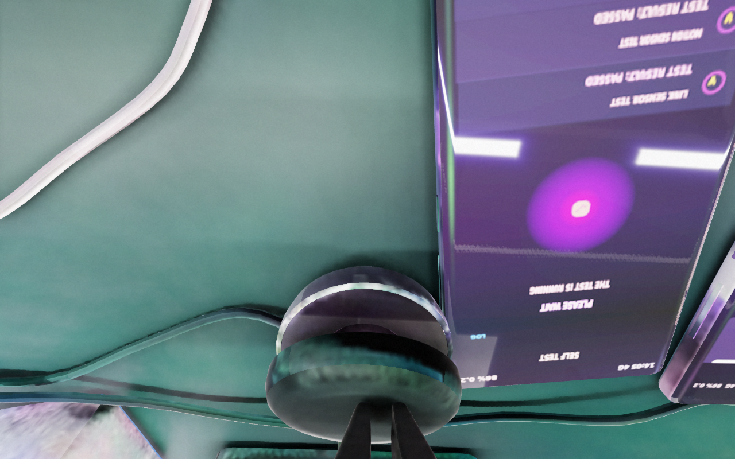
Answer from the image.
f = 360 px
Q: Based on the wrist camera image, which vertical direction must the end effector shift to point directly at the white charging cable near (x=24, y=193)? up
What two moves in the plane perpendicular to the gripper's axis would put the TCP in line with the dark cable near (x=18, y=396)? left by 0.129 metres, down by 0.024 metres
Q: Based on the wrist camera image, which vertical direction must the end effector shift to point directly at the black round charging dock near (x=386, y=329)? up
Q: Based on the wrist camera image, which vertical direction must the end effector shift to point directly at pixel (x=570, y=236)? up
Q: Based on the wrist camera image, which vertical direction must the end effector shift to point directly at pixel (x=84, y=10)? up
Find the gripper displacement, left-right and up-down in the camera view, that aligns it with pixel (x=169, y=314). left by 0.073 metres, up by 0.006 metres
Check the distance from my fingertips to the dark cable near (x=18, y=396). 0.135 metres
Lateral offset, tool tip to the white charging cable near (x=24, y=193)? left by 0.099 metres
